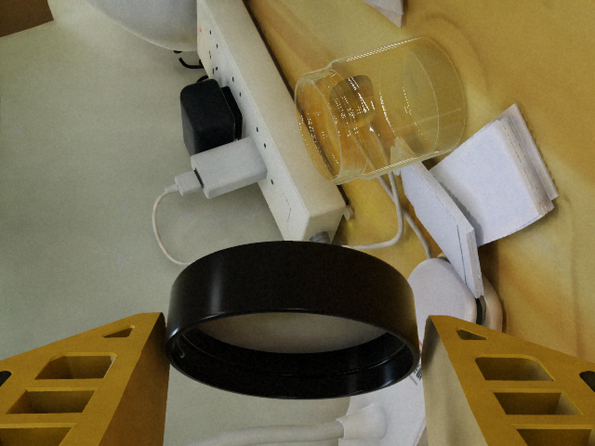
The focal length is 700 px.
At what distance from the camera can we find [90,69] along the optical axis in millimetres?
684

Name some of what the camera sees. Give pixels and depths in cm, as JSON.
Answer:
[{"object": "black power adapter", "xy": [201, 131], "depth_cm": 46.3}, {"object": "white usb charger", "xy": [250, 169], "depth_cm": 46.1}, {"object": "white cable", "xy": [391, 194], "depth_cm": 35.8}, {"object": "clear jar", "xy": [344, 119], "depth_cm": 25.6}, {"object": "black jar lid", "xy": [219, 327], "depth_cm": 14.7}]

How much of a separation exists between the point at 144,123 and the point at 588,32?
0.469m

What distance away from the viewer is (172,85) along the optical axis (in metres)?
0.656

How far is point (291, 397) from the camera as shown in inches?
6.13

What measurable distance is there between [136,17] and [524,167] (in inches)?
15.09

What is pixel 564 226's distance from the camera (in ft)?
0.787

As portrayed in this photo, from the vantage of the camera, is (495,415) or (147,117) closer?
(495,415)

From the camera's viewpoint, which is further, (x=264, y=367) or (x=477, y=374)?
(x=264, y=367)

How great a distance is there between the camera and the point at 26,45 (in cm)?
72.4

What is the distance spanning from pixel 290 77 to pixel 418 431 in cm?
24.1

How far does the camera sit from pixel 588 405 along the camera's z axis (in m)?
0.102

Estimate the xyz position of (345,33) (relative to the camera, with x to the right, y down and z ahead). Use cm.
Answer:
(2.4, -9.5, 35.3)

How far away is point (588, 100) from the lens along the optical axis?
0.687 ft

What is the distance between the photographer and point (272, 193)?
0.471 m

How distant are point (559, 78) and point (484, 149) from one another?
4.3 centimetres

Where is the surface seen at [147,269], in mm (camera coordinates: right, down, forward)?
(-105, 33, 488)

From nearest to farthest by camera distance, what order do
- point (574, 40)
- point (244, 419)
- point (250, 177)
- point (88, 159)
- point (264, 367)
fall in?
point (264, 367)
point (574, 40)
point (244, 419)
point (250, 177)
point (88, 159)
